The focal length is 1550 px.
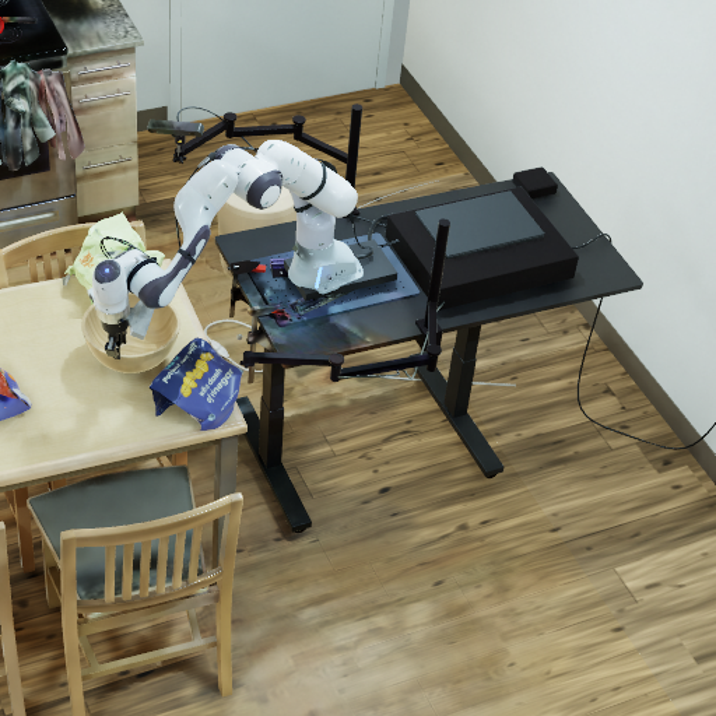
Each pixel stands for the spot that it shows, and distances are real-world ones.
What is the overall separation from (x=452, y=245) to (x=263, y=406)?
81.1cm

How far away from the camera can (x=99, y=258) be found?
4.508 meters

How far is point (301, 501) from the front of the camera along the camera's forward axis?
502.4 centimetres

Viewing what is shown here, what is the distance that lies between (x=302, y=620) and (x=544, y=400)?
1326 millimetres

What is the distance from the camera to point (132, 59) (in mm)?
5568

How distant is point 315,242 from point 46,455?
98.9 cm

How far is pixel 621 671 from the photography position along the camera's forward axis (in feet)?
15.557

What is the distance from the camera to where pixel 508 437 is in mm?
5428

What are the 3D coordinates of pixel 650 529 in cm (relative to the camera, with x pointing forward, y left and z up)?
(517.1, -97.5, -57.0)

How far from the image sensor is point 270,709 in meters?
4.543

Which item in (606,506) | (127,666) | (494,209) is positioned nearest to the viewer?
(127,666)

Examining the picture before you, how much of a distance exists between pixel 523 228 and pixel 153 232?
5.979ft

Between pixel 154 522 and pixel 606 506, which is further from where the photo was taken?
pixel 606 506

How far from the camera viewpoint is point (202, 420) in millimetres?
4229

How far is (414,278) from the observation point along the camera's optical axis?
476.5 cm

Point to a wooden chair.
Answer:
(143,564)

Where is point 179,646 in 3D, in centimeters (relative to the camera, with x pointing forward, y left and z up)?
(444.4, 51.0, -82.6)

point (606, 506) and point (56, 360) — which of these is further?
point (606, 506)
